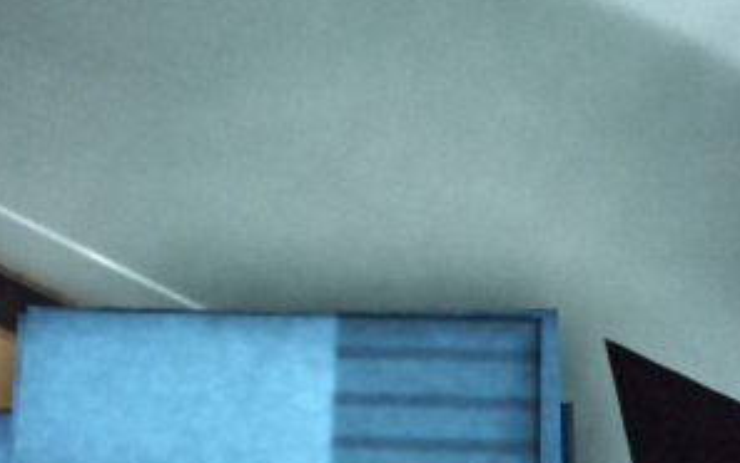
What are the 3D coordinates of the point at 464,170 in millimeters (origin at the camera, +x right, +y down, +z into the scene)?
(18, -11, 222)

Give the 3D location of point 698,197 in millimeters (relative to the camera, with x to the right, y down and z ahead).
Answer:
(61, -6, 217)

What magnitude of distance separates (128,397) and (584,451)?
8.2 centimetres

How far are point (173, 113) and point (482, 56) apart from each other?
6.0 cm

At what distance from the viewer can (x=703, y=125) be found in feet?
0.722

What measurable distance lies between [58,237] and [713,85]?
128 mm

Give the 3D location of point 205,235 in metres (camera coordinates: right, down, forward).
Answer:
(-0.031, 0.001, 0.226)

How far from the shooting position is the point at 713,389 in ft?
0.691

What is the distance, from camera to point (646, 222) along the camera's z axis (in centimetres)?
21.7

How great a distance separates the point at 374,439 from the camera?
186 mm

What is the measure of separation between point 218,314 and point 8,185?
64 millimetres

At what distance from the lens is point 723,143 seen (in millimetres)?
219

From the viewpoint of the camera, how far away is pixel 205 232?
0.226m

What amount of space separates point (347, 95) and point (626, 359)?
0.072 metres

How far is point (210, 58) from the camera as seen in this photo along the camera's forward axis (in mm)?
230

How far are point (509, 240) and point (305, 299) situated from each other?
40 mm

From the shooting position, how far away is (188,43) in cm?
23.1

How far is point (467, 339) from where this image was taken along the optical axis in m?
0.189
